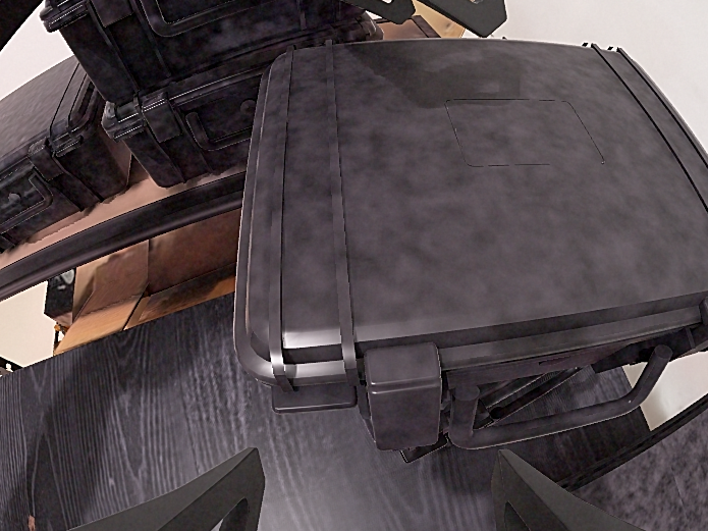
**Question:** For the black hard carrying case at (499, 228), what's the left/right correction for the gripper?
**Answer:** right: 4.5 cm

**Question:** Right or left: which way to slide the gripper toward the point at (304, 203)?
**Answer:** left

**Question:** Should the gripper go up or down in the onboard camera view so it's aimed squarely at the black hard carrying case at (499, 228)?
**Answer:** up

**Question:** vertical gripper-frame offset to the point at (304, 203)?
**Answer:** up: 6.2 cm

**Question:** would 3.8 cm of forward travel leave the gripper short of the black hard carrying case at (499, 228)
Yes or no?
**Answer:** yes

